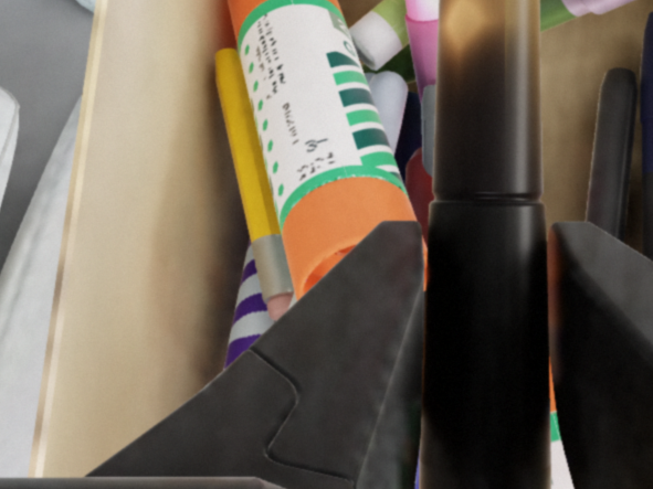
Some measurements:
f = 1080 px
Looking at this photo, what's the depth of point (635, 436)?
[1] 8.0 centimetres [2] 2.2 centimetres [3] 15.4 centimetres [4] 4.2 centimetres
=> 1
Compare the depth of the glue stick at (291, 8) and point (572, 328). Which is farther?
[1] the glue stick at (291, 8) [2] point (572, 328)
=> 1
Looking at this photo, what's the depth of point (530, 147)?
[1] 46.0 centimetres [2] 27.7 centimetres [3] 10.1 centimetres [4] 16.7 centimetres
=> 3
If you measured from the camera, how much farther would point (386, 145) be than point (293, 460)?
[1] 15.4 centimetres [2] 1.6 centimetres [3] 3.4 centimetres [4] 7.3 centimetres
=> 1
